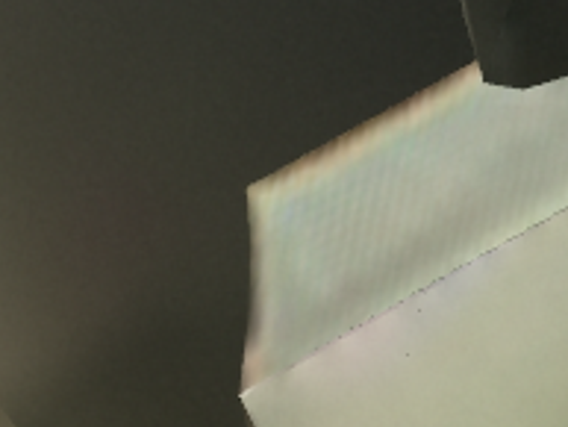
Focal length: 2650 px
Input: the camera and point 498,275 less than 20 centimetres apart? Answer yes or no.
Output: No
Input: How far into the scene is point 419,192, counting from the camera? A rough figure will do. Spell it out.
Output: Thirty-six centimetres
Input: Find the real distance, not the image one, between point 48,316 and point 419,192. A rough figure will do. Spell it out.
Output: Eighty-one centimetres
Input: Point 548,298 is how far from the camera? A rough figure will do. Spell it out.
Output: Thirty-seven centimetres
Input: I'm trying to tell which is farther from the camera, point 554,366 or point 154,98.
Output: Point 154,98
Input: Give me the depth of point 48,316. A rough figure will do. Spell it out.
Output: One hundred sixteen centimetres
